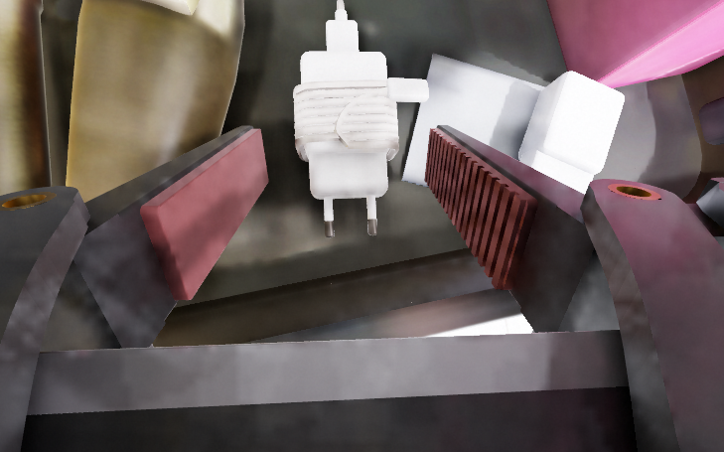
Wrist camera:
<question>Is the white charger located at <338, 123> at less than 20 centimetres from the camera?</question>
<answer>Yep.</answer>
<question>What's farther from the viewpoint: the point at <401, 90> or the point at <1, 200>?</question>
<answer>The point at <401, 90>.</answer>
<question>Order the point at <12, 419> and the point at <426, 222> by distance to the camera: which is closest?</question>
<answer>The point at <12, 419>.</answer>
